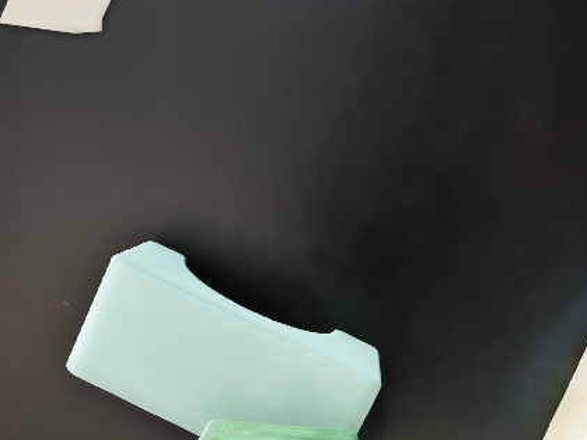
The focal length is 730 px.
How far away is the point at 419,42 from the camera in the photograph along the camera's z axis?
0.168 m

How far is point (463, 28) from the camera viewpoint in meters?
0.167

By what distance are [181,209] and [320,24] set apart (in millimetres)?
55

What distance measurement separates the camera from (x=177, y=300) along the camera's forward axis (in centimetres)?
14.8

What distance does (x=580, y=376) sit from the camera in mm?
171

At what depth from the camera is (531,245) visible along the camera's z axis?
170 mm

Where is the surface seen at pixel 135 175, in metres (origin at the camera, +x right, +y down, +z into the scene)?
(-0.038, -0.011, 0.177)

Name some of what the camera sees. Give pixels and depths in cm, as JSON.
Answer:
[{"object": "pale block", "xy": [240, 376], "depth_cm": 14.8}]

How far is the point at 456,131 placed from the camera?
0.554 ft

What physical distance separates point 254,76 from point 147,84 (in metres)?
0.026

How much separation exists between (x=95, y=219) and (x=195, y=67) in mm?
44

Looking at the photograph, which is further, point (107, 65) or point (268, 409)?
point (107, 65)

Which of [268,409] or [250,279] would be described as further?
[250,279]

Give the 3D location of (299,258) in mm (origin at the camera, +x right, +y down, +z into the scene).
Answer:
(1, 9, 175)

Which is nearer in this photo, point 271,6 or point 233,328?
point 233,328

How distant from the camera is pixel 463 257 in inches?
6.74

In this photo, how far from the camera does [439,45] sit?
0.549ft

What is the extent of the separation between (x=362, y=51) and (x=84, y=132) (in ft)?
0.227
